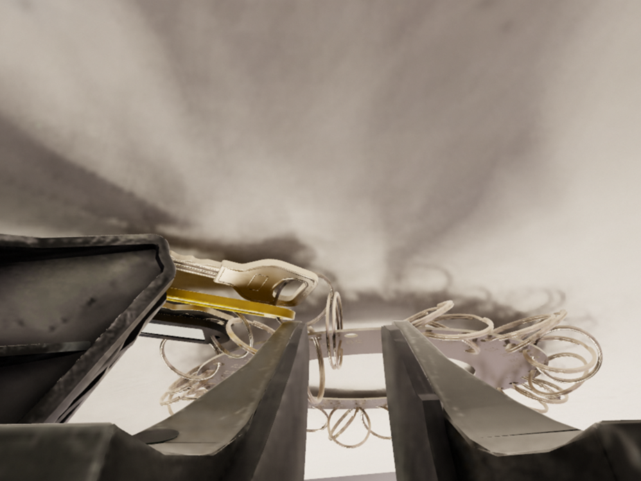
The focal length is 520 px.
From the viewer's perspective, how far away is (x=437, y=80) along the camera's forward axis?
0.09 meters

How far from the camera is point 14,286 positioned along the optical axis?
0.11m

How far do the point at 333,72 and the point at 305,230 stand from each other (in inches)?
1.99

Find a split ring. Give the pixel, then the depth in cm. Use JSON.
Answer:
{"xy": [338, 366], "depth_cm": 15.0}

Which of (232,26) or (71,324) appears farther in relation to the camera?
(71,324)

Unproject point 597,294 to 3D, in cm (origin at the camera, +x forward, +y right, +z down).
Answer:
(16.6, 8.7, 1.7)

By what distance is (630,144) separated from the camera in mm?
105

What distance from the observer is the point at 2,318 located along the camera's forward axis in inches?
4.08

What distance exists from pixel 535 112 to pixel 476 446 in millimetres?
63

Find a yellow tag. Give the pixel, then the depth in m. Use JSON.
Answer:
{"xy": [219, 300], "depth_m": 0.140}

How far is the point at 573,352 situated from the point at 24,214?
20.1 cm

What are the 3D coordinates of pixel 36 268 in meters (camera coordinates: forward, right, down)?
(0.111, -0.060, 0.006)

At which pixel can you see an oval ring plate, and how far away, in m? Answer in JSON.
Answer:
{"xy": [480, 352], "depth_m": 0.183}

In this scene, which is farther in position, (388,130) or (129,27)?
(388,130)

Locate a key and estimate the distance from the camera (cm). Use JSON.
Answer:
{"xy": [253, 280], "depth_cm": 14.0}

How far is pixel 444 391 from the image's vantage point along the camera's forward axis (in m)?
0.09

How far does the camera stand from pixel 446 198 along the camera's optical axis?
4.75 inches

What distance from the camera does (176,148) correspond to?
106 mm

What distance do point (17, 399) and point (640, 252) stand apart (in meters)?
0.15

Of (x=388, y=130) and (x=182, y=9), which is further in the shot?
(x=388, y=130)

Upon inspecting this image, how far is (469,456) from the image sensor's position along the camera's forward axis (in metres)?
0.07
